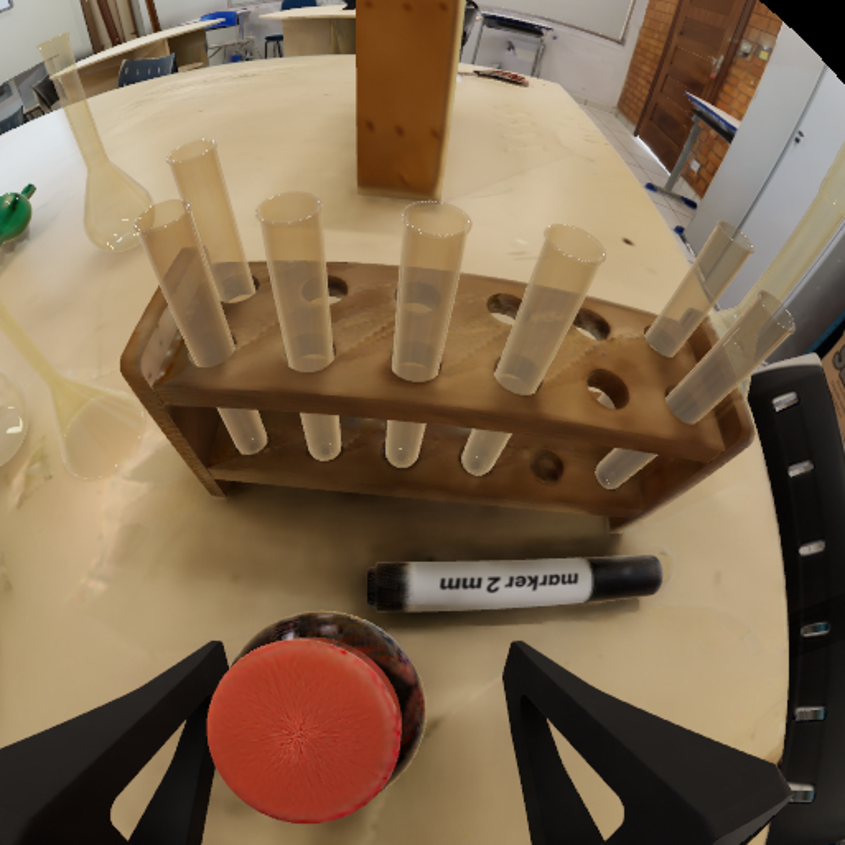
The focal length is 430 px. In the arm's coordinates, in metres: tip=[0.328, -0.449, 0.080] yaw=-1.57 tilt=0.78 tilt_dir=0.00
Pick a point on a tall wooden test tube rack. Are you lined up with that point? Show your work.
Tall wooden test tube rack: at (412, 102)
Going straight down, the gripper lands at: (365, 663)
Error right in the image ≈ 0.030 m
Error up in the image ≈ 0.300 m
Image right, in the arm's axes = (cos(yaw), sin(yaw)) = (cos(-1.57), sin(-1.57)) = (0.001, -1.000)
Image up, in the arm's axes = (-sin(yaw), cos(yaw)) = (1.000, 0.001)
Move = error right · image right + error up · image up = 0.030 · (0.001, -1.000) + 0.300 · (1.000, 0.001) = (0.300, -0.030) m
Target = tip + move = (0.328, -0.449) + (0.300, -0.030) = (0.628, -0.479) m
Length of the move = √(0.300² + (-0.030)²) = 0.301 m
Lined up (within 0.02 m)? 0.301 ≥ 0.02, so no
